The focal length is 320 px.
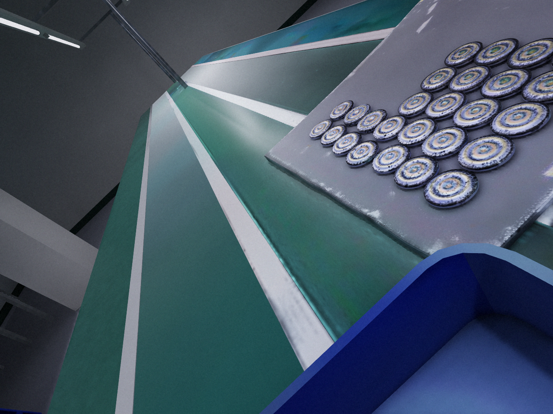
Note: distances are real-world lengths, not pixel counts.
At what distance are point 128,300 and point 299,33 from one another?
1.183m

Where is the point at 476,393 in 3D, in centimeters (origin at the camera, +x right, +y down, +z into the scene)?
(12.7, 11.9, 20.1)

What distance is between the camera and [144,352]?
48.3cm

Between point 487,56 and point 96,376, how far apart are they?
0.751 meters

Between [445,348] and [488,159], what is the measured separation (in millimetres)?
178

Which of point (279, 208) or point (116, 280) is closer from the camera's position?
point (279, 208)

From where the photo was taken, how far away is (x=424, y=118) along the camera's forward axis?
0.393 m

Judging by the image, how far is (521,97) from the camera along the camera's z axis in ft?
1.081

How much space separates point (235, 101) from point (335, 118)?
74.3 centimetres

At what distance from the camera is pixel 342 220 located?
0.390 meters

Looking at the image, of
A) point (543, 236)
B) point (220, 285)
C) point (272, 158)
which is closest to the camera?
point (543, 236)

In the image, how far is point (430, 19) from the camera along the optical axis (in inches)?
22.58

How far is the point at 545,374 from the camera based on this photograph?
0.187 meters

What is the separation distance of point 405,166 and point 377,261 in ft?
0.381

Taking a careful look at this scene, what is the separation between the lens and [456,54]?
0.438 m

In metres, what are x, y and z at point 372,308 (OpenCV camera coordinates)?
(0.062, 0.065, 0.203)

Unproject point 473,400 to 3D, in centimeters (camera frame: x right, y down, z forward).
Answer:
(12.4, 12.2, 20.0)

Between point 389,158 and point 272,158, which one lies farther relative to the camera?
point 272,158

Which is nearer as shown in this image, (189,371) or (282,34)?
(189,371)

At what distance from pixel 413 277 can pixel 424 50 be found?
468 mm

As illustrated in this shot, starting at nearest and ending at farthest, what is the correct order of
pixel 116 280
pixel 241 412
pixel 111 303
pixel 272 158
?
pixel 241 412
pixel 272 158
pixel 111 303
pixel 116 280

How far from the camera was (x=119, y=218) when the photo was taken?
1.179m

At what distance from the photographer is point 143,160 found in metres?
1.708
